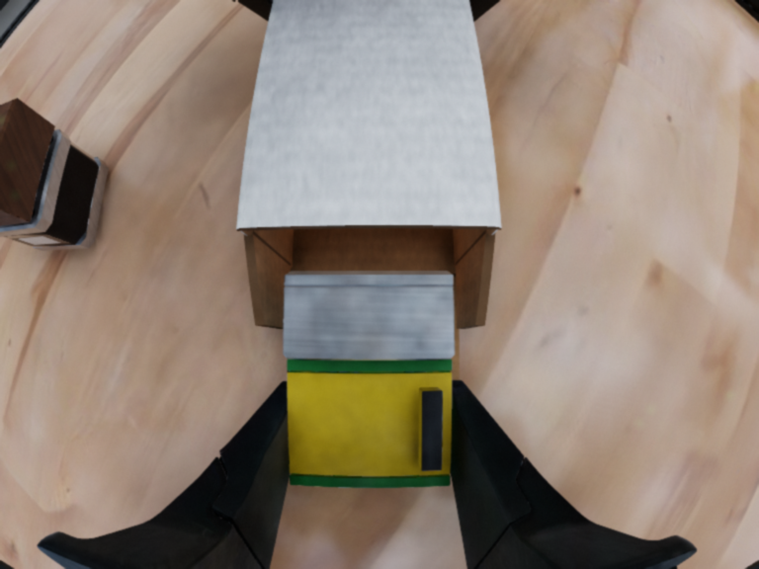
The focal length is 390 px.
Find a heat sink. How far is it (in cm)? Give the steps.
Pixel: (414, 311)
Edge pixels: (283, 315), (454, 315)
Size in pixels = 454 - 283 = 171 px
Physical size: about 4.2 cm
Distance from the camera = focal length * physical size / size in pixels = 390 * 4.2 / 171 = 9.6 cm
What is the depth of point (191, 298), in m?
0.141
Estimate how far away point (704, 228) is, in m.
0.145
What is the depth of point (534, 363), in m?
0.137
